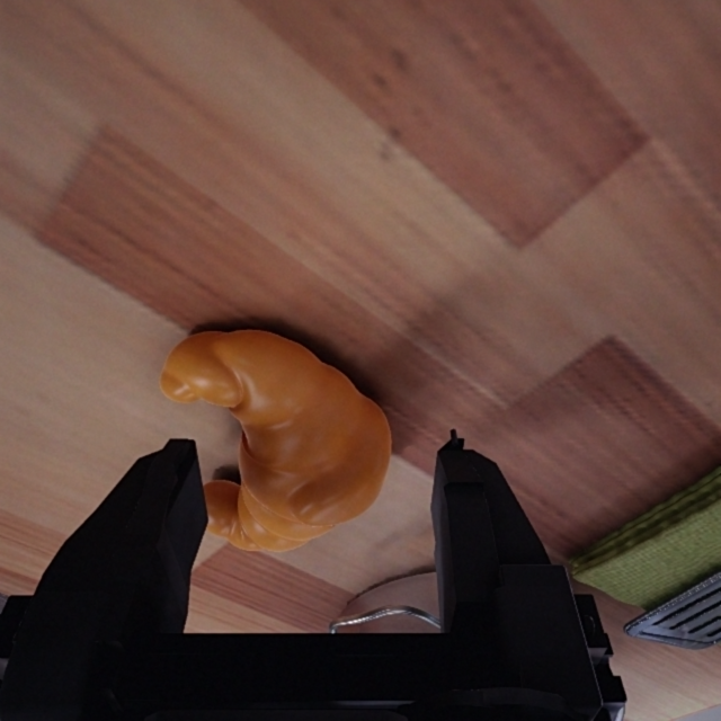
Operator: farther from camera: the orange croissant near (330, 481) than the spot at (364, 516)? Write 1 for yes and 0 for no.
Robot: 0
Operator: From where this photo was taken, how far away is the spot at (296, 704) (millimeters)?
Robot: ~95 mm
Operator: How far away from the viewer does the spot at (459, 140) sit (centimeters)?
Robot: ~10.6 cm
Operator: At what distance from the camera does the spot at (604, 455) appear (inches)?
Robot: ~6.2 in
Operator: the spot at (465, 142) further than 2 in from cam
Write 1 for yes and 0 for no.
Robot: 1
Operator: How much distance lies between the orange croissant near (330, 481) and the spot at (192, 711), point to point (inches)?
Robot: ~2.7 in
